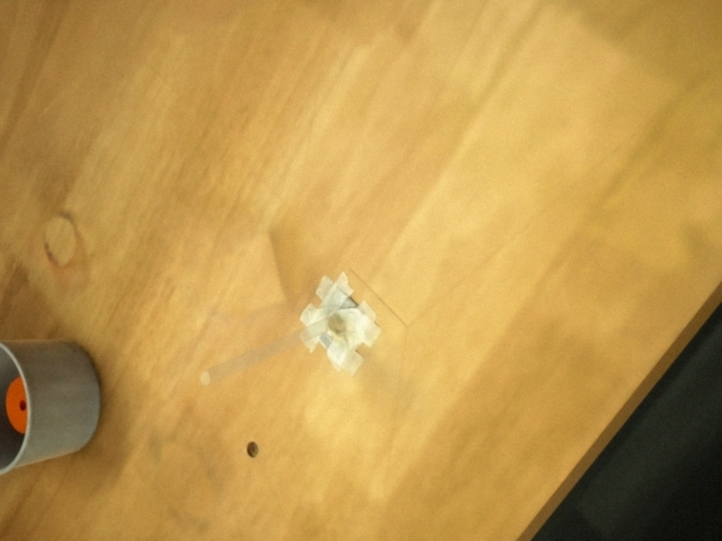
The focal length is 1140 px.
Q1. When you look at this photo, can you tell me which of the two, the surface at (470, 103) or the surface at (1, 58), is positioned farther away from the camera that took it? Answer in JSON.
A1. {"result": "surface at (1, 58)"}

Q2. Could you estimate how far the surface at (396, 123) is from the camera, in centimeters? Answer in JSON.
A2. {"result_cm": 59.2}

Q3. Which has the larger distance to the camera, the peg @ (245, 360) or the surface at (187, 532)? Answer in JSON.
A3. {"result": "surface at (187, 532)"}

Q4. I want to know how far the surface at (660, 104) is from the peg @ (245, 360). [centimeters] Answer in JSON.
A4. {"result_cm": 22.9}

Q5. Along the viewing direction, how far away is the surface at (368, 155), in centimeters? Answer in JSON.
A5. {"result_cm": 60.4}

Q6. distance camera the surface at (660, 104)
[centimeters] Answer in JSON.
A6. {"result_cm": 50.3}

